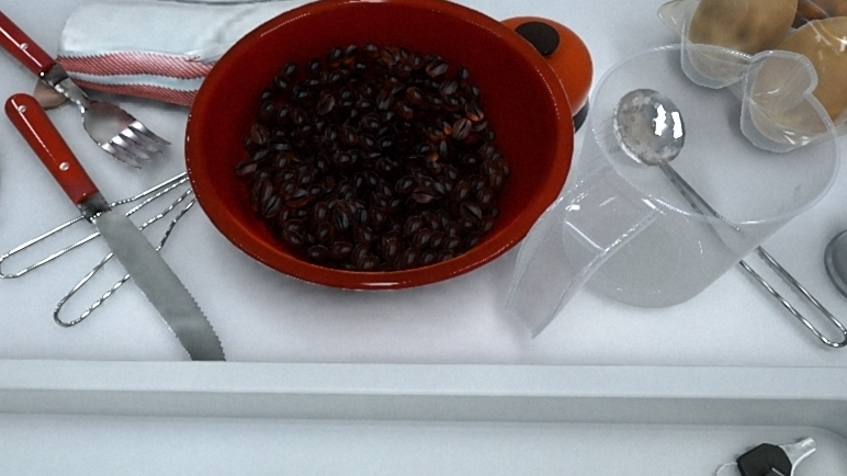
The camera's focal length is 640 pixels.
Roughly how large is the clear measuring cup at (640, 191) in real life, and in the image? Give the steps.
Actual size ~ 14.0 cm
Endpoints: (509, 292), (810, 61)
Size in the image = sqrt((810 - 509)**2 + (292 - 61)**2) = 379 px
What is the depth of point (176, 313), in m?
0.284
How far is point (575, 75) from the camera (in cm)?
30.8
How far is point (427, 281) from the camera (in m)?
0.229
